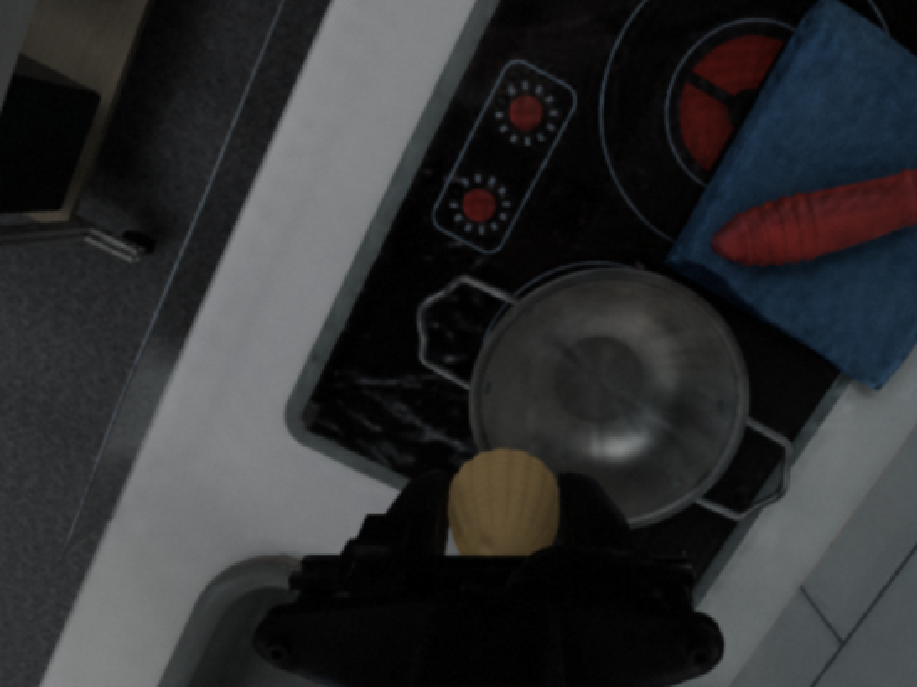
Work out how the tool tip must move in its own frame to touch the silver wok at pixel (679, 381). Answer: right 67 millimeters / up 25 millimeters / forward 45 millimeters
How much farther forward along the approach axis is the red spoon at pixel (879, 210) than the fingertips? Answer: 26 millimeters
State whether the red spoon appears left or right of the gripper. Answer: right
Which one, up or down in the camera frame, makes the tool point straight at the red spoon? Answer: up
